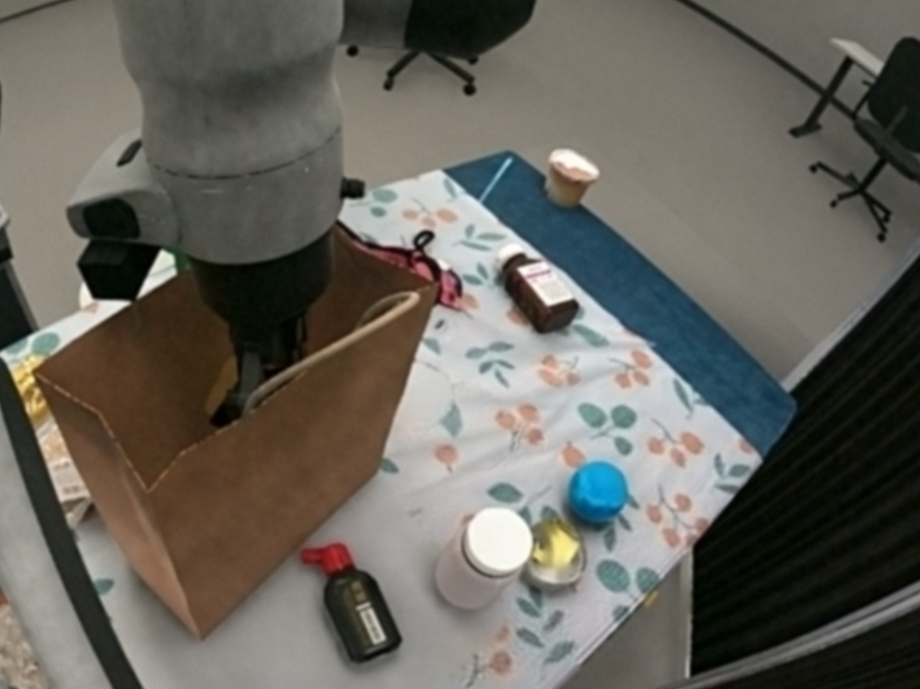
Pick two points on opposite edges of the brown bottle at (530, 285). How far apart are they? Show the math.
Actual size ≈ 10.4 cm
Endpoints: (509, 260), (565, 326)
Size in the image = sqrt((565 - 509)^2 + (326 - 260)^2) = 87 px
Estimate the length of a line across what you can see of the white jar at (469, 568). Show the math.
Actual size ≈ 5.5 cm
Endpoints: (446, 550), (500, 593)
Size in the image = sqrt((500 - 446)^2 + (593 - 550)^2) = 69 px
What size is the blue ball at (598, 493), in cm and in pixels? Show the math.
Actual size ≈ 5.7 cm
Endpoints: (598, 461), (598, 521)
Size in the image = 521 - 461 = 60 px
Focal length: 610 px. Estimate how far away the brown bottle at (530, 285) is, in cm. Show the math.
Distance from the camera = focal length * actual size / size in the image = 610 * 10.4 / 87 = 72.9 cm
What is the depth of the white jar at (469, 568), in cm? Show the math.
Distance from the camera = focal length * actual size / size in the image = 610 * 5.5 / 69 = 48.6 cm
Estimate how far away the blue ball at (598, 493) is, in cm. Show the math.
Distance from the camera = focal length * actual size / size in the image = 610 * 5.7 / 60 = 58.0 cm
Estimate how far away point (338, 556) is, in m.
0.485
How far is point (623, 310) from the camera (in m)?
0.761
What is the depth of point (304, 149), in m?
0.213
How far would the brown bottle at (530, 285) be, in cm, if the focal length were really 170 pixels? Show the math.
Distance from the camera = focal length * actual size / size in the image = 170 * 10.4 / 87 = 20.3 cm
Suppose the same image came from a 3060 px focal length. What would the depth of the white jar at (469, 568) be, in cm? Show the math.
Distance from the camera = focal length * actual size / size in the image = 3060 * 5.5 / 69 = 243.9 cm
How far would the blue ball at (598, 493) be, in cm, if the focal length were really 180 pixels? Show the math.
Distance from the camera = focal length * actual size / size in the image = 180 * 5.7 / 60 = 17.1 cm
